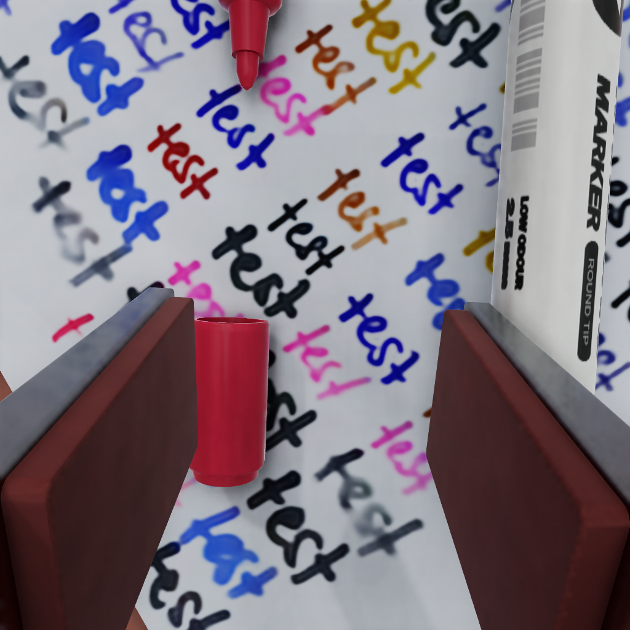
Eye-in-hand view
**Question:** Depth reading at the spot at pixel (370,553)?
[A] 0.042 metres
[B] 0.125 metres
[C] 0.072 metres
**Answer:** [B]

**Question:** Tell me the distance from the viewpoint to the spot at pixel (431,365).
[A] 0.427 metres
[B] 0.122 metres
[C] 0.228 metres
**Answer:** [B]

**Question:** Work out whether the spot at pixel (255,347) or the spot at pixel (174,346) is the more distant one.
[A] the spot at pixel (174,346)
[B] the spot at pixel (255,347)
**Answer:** [B]

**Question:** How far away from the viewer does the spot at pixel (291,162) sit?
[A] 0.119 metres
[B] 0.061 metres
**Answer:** [A]

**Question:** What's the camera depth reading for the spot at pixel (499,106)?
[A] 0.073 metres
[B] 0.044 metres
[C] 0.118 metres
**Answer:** [C]

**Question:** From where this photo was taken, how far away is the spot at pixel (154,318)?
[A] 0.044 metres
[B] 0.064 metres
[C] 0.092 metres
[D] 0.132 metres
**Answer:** [B]

